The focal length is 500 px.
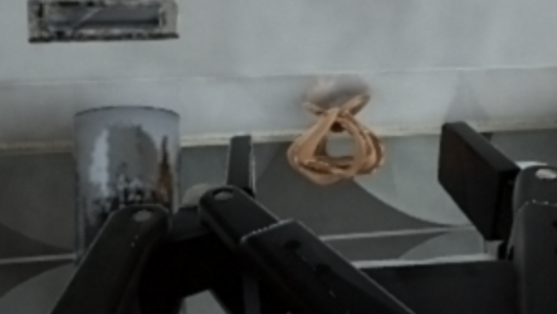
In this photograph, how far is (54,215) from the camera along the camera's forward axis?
0.28 m

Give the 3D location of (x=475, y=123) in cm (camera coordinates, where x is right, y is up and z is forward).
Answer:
(12.4, 2.1, 32.2)

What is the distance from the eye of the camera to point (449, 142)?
0.516 ft

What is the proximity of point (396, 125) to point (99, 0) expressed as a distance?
0.19 meters

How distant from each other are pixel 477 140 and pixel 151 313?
10.0 centimetres

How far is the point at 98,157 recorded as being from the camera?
210mm

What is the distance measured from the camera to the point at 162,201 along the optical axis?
0.22 m

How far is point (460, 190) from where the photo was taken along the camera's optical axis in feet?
0.50

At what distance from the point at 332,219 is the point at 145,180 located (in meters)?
0.14

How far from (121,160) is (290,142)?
0.418 ft

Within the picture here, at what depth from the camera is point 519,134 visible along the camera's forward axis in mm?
337

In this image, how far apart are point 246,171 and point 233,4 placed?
0.269ft

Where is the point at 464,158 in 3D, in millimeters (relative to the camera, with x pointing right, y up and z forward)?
(54, 0, 148)

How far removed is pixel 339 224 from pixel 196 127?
0.11 m

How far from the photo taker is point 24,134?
0.830 ft

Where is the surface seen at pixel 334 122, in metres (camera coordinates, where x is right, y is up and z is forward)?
(0.024, 0.015, 0.221)

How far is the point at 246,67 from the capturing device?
186 mm

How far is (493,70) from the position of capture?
206 mm
